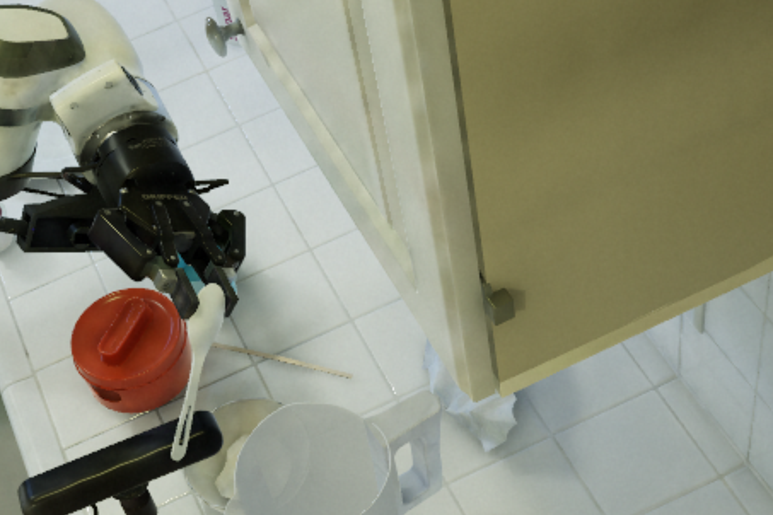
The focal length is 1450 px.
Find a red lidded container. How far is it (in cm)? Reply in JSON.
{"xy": [135, 360], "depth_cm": 146.7}
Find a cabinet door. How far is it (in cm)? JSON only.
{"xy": [340, 69], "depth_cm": 78.4}
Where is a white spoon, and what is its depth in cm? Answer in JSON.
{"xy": [203, 331], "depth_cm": 111.2}
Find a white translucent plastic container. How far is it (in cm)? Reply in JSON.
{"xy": [299, 512], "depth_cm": 132.6}
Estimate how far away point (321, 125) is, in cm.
94.0
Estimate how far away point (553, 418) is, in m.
1.396
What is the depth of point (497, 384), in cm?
85.4
